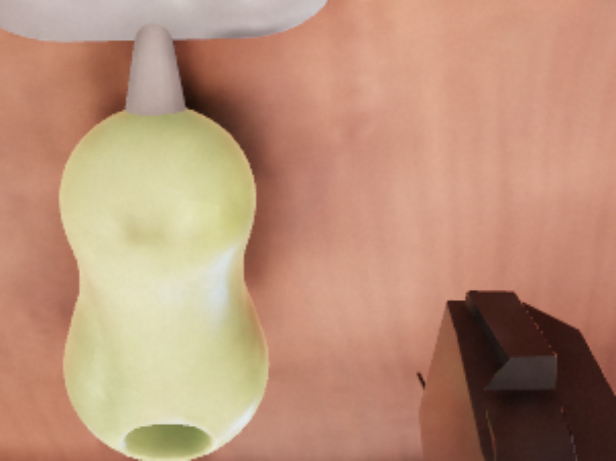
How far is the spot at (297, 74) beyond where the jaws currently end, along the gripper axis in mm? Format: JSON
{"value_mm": 19}
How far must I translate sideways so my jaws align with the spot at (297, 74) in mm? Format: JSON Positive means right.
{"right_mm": 10}
